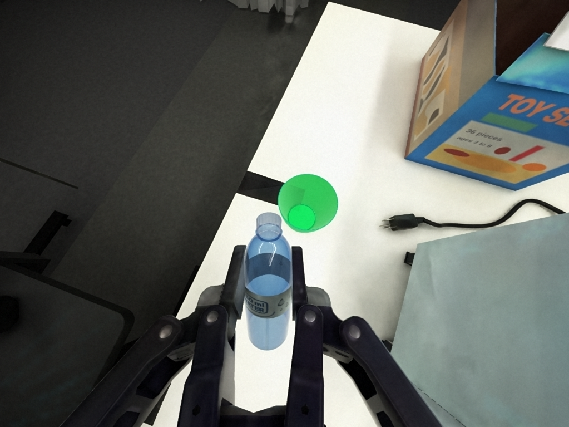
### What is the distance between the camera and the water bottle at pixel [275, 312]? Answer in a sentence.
Measured from the camera, the water bottle at pixel [275, 312] is 12.5 cm away.

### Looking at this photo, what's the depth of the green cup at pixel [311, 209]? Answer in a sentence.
The camera is separated from the green cup at pixel [311, 209] by 32.6 cm.

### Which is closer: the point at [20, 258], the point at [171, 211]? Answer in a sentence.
Weighing the point at [20, 258] against the point at [171, 211] for camera distance, the nearer is the point at [20, 258].

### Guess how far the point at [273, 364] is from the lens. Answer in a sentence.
In camera coordinates, the point at [273, 364] has a depth of 26.3 cm.

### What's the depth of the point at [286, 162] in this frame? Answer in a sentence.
Seen from the camera, the point at [286, 162] lies at a depth of 35.4 cm.

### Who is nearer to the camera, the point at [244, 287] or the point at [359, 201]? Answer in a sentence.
Of the point at [244, 287] and the point at [359, 201], the lower depth value goes to the point at [244, 287].

